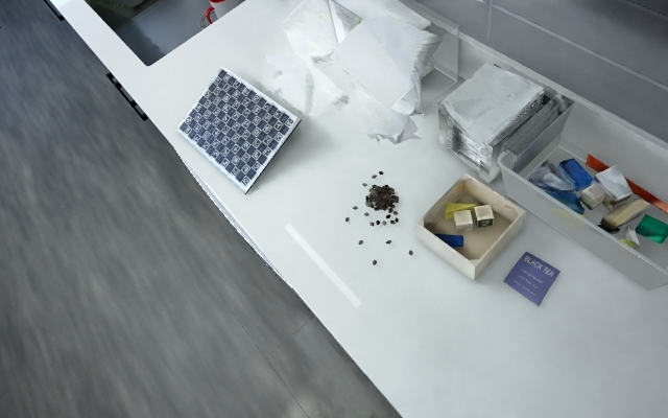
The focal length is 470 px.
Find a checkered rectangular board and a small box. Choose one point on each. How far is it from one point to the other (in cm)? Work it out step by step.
Checkered rectangular board: at (235, 116), depth ≈ 110.5 cm
Small box: at (492, 241), depth ≈ 85.6 cm
Gap across the image ≈ 58.8 cm
Depth gap = 110.5 − 85.6 = 24.9 cm
Straight-line distance = √(gap across the image² + depth gap²) = √(58.8² + 24.9²) = 63.9 cm
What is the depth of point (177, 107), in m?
1.227
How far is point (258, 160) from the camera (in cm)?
104.1
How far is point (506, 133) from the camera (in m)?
0.853
